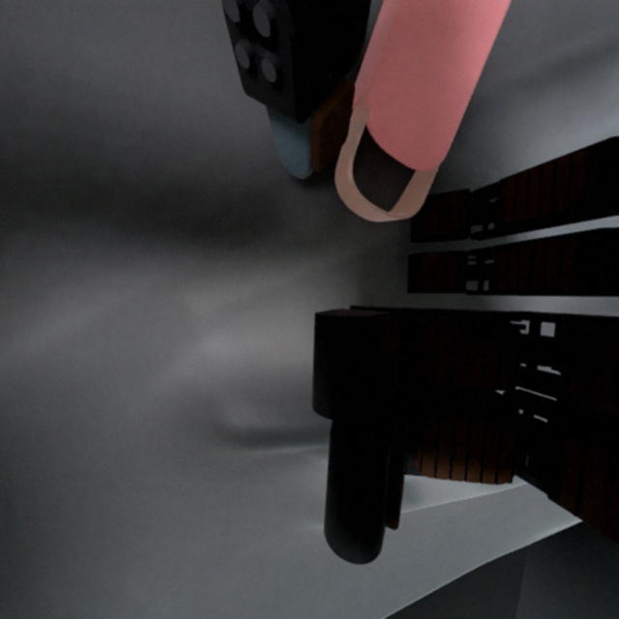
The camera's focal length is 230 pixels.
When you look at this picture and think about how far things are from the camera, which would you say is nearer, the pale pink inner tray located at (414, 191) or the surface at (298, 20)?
the surface at (298, 20)
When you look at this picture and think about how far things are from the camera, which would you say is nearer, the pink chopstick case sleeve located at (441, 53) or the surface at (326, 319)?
the surface at (326, 319)
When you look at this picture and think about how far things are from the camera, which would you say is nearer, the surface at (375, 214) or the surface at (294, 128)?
the surface at (294, 128)
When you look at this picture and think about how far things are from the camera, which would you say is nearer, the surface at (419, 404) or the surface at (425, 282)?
the surface at (419, 404)
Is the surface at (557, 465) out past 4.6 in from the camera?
nope
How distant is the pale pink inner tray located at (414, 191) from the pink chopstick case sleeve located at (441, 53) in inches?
1.7 in
